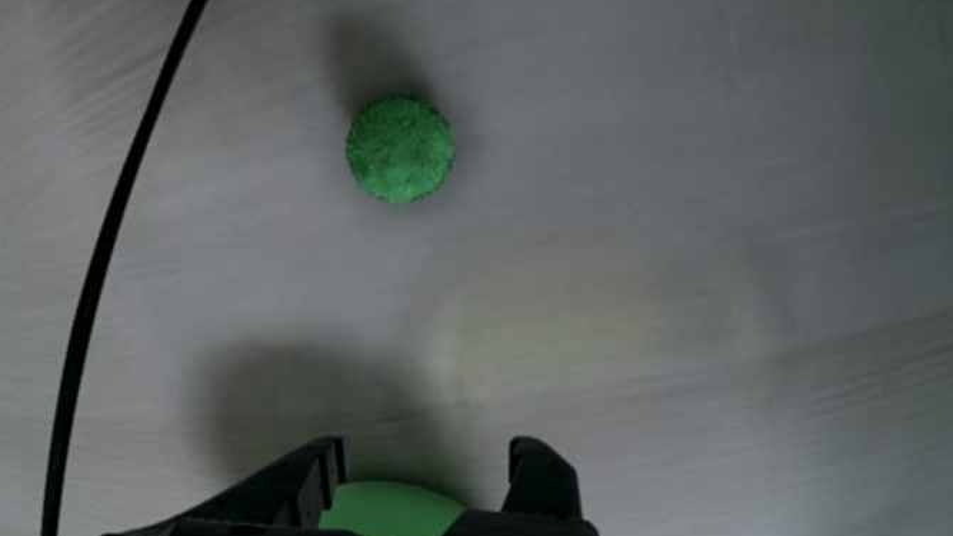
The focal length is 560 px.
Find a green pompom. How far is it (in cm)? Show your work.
Pixel: (386, 166)
Opposite edges: (346, 149), (454, 149)
Apparent size = 454 − 346 = 108 px
Real size ≈ 2.7 cm
Distance from the camera = focal length × real size / apparent size = 560 × 2.7 / 108 = 14.0 cm
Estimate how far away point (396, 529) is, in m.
0.167
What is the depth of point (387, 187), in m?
0.135
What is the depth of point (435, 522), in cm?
17.8
